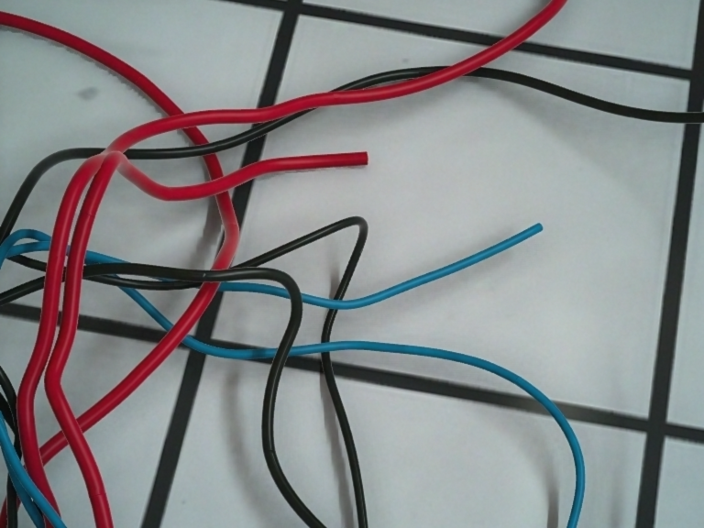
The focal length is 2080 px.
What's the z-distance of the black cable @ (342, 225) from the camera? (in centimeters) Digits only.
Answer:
44.2
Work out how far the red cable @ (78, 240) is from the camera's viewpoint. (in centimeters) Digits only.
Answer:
39.7
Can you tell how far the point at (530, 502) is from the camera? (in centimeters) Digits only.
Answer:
43.4
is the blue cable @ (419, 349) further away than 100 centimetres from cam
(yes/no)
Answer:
no
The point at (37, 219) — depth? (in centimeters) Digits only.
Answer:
46.9
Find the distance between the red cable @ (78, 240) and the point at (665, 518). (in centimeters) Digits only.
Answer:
13.6
